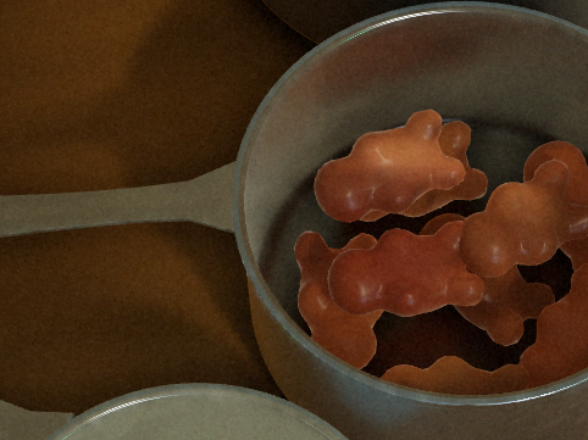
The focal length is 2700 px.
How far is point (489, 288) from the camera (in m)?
0.420
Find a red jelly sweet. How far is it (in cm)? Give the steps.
Pixel: (547, 212)
Endpoints: (499, 185), (544, 261)
Apparent span = √((544 − 499)² + (261 − 185)²) = 88 px
Physical span ≈ 1.4 cm
Depth = focal length × physical span / apparent span = 2700 × 1.4 / 88 = 43.0 cm
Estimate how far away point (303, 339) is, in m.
0.392
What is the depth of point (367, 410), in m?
0.399
